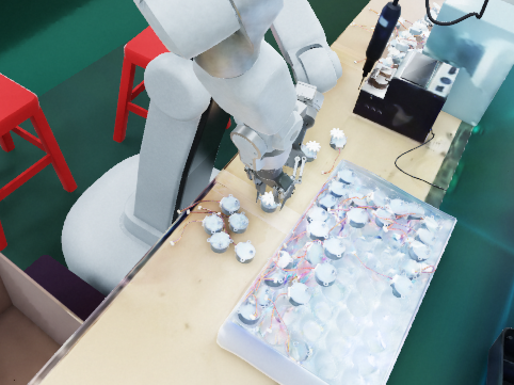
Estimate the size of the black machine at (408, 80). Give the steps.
Real span ≈ 19.4 cm
Opposite edges: (388, 128), (421, 53)
Span in the image = √((421 - 388)² + (128 - 53)²) = 82 px
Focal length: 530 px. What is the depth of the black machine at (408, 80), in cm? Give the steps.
Depth = focal length · real span / span in the image = 530 · 19.4 / 82 = 125.4 cm
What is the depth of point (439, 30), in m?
1.26
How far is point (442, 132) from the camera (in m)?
1.34
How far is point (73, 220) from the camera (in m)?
1.59
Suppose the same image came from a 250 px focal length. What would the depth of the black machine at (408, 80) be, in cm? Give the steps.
Depth = focal length · real span / span in the image = 250 · 19.4 / 82 = 59.1 cm
